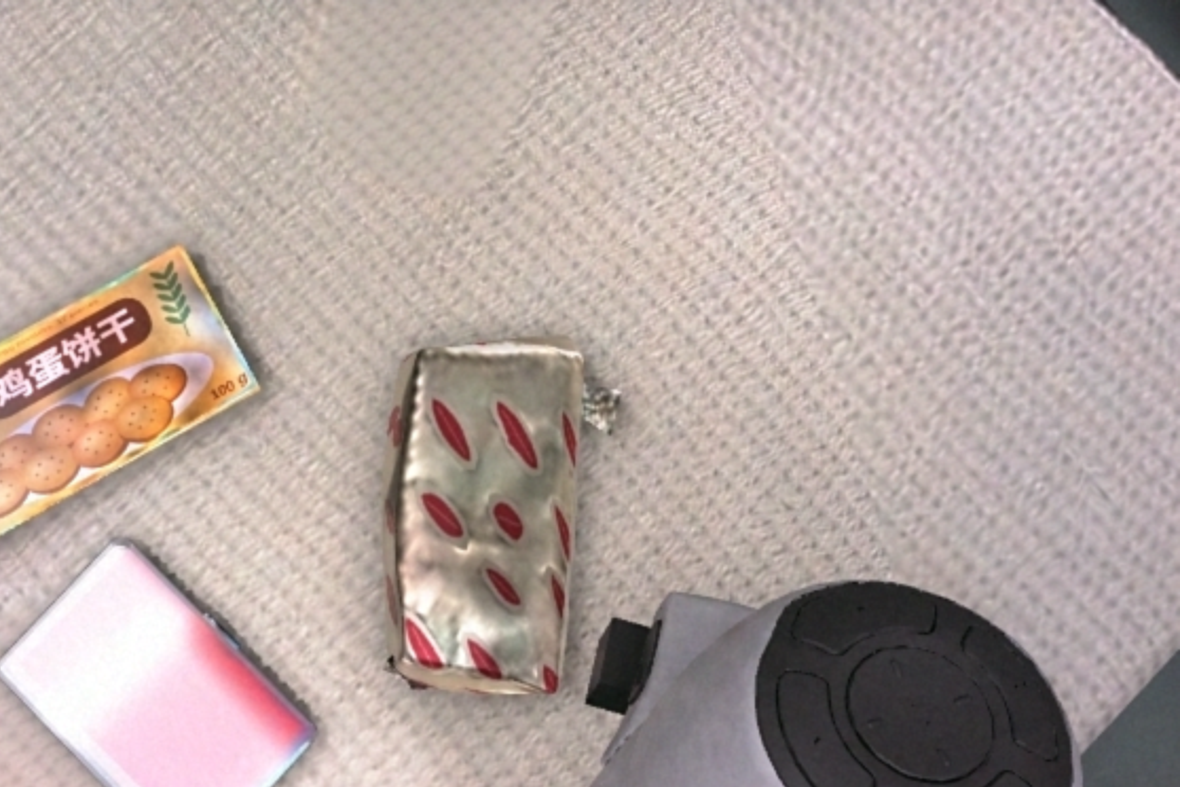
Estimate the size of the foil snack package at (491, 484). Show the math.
Physical size ~ 15.6 cm
Endpoints: (457, 691), (516, 339)
Size in the image = sqrt((516 - 457)**2 + (691 - 339)**2) = 357 px
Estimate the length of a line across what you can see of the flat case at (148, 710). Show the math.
Physical size ~ 8.2 cm
Endpoints: (89, 770), (227, 632)
Size in the image = sqrt((227 - 89)**2 + (770 - 632)**2) = 195 px
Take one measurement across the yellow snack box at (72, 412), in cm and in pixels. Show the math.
Physical size ~ 7.5 cm
Endpoints: (26, 328), (105, 473)
Size in the image = sqrt((105 - 26)**2 + (473 - 328)**2) = 165 px
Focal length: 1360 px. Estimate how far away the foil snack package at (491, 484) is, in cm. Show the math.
Depth = focal length * physical size / size in the image = 1360 * 15.6 / 357 = 59.4 cm
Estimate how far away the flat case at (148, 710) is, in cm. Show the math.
Depth = focal length * physical size / size in the image = 1360 * 8.2 / 195 = 57.2 cm
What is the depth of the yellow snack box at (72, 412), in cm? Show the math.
Depth = focal length * physical size / size in the image = 1360 * 7.5 / 165 = 61.8 cm
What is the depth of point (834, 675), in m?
0.29
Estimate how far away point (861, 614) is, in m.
0.30
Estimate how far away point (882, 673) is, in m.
0.29
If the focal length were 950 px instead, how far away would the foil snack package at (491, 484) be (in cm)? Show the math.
Depth = focal length * physical size / size in the image = 950 * 15.6 / 357 = 41.5 cm
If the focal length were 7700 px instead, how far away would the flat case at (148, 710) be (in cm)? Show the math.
Depth = focal length * physical size / size in the image = 7700 * 8.2 / 195 = 323.8 cm
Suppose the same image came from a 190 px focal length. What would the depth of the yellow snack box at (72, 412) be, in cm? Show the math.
Depth = focal length * physical size / size in the image = 190 * 7.5 / 165 = 8.6 cm
